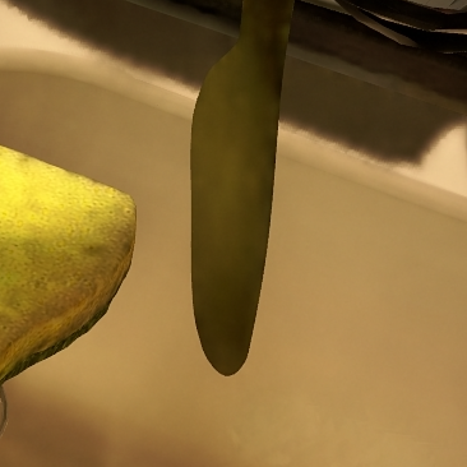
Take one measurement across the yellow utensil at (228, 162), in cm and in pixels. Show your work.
True size ≈ 2.1 cm
Endpoints: (190, 158), (275, 168)
Size in pixels = √((275 − 190)² + (168 − 158)²) = 86 px
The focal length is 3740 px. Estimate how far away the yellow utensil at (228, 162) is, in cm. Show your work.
Distance = focal length × true size / size in pixels = 3740 × 2.1 / 86 = 91.3 cm
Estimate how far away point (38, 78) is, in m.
1.11
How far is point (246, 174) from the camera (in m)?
0.89
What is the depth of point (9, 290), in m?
1.05
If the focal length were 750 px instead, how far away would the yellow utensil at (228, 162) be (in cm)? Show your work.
Distance = focal length × true size / size in pixels = 750 × 2.1 / 86 = 18.3 cm
